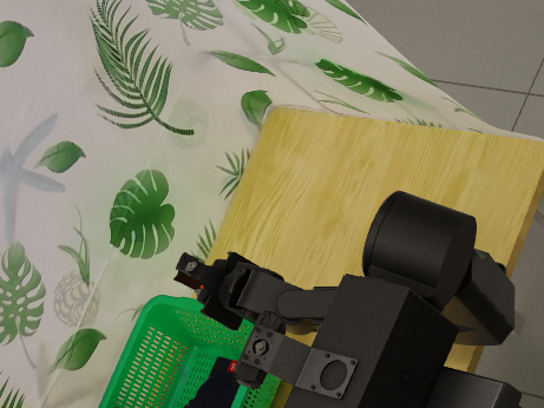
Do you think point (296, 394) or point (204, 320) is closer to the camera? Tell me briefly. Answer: Looks like point (296, 394).
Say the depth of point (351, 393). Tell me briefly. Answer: 2.58 m or so.
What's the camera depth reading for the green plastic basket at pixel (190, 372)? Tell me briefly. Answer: Approximately 3.47 m.
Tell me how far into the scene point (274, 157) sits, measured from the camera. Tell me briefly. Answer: The camera is 3.59 m from point (274, 157).
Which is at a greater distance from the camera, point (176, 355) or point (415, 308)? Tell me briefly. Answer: Point (176, 355), it's more distant.
